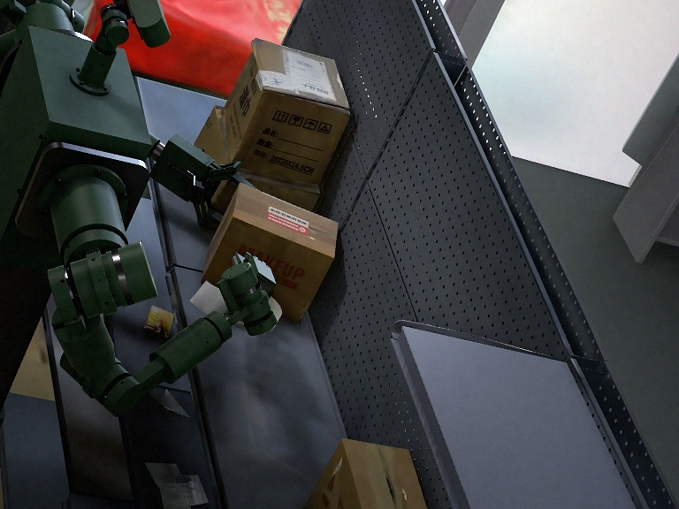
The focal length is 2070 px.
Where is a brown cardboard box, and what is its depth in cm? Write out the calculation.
Location: (308, 118)
Edges: (269, 174), (304, 51)
Size in pixels = √((304 − 269)² + (174 − 51)²) = 128 px
Real size ≈ 26.7 cm
Depth = focal length × real size ÷ size in pixels = 2070 × 26.7 ÷ 128 = 431.8 cm
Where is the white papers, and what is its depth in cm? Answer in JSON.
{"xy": [169, 477], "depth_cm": 392.5}
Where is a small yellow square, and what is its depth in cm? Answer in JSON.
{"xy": [162, 325], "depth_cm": 432.5}
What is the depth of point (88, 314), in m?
3.128
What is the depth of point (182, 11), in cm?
526.0
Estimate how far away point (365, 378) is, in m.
3.770
